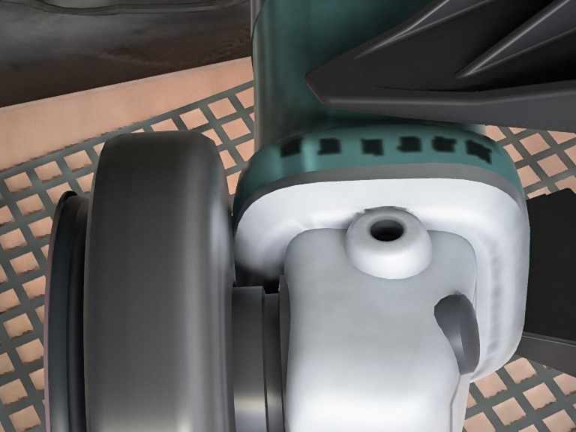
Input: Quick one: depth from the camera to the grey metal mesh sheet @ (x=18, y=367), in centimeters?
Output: 64.6 centimeters
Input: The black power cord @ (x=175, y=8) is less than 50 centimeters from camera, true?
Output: No
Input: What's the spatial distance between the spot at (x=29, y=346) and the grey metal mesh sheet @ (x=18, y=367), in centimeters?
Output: 1.1 centimeters
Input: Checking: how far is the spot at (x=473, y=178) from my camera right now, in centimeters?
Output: 37.6 centimeters
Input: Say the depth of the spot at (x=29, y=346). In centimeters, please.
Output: 65.4 centimeters
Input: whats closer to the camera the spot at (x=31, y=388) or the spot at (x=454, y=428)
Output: The spot at (x=454, y=428)
